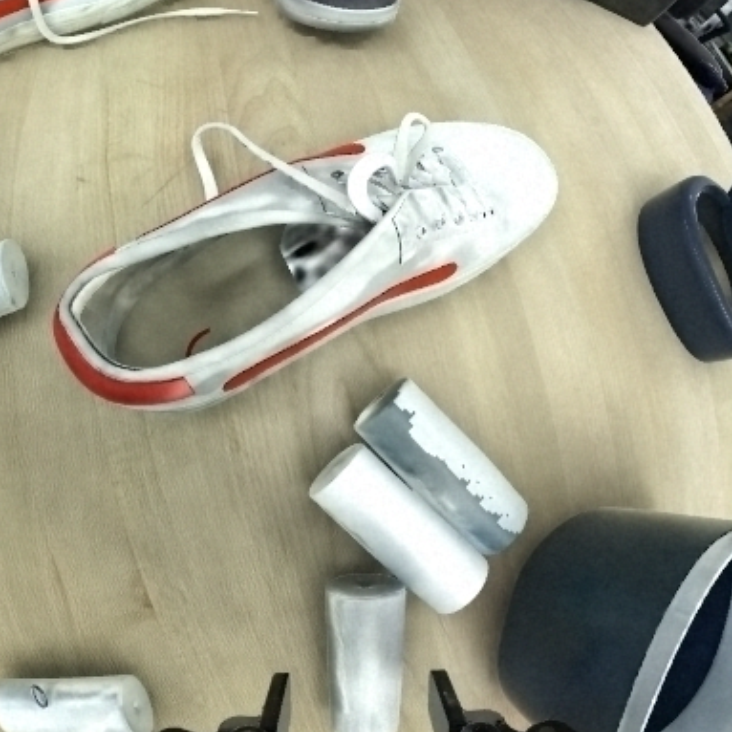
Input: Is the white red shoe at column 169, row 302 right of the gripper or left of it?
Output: Left
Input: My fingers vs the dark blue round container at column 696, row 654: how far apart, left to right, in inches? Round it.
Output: Right by 8 in
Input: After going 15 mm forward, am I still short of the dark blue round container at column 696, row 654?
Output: Yep
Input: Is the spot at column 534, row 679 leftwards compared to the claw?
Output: Nope
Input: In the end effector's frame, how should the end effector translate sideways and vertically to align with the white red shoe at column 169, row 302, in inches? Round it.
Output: Left by 3 in, up by 6 in
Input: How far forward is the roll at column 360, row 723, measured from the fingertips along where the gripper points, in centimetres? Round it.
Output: 1 cm
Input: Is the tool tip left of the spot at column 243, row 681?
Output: Nope
